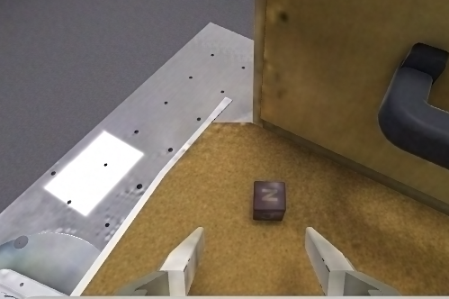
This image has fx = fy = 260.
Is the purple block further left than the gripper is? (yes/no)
No
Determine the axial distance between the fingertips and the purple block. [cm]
Projected onto the approach axis, the distance from the fingertips to the purple block comes to 5.8 cm.
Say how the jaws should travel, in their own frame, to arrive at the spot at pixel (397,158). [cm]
Using the gripper's own axes, the move from the fingertips to the spot at pixel (397,158) is 14.2 cm to the right, 5.0 cm up and 7.5 cm forward.
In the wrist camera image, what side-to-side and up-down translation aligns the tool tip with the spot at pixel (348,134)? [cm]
Pointing the fingers straight at the spot at pixel (348,134) calls for a shift of 9.7 cm to the right and 7.2 cm up.
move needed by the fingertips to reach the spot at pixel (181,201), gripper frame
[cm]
In the tool frame, the spot at pixel (181,201) is offset from the fingertips by 7.9 cm to the left, 0.1 cm up and 9.0 cm forward.
